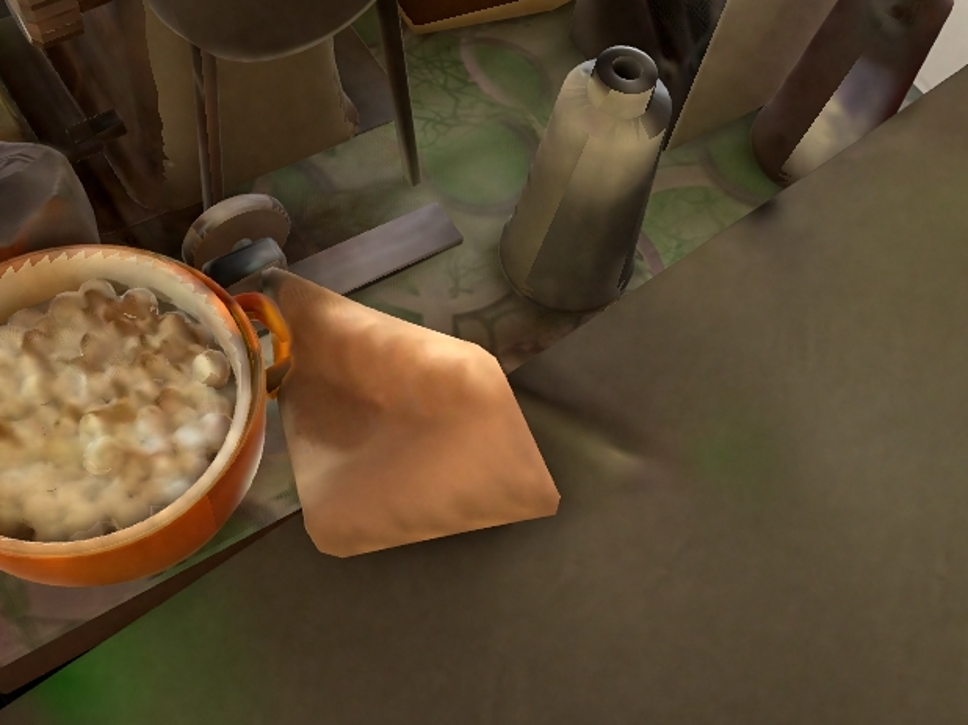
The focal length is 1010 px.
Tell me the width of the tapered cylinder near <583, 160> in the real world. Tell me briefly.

The span of the tapered cylinder near <583, 160> from edge to edge is 5 centimetres.

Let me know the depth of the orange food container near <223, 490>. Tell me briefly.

The z-distance from the camera to the orange food container near <223, 490> is 35 centimetres.

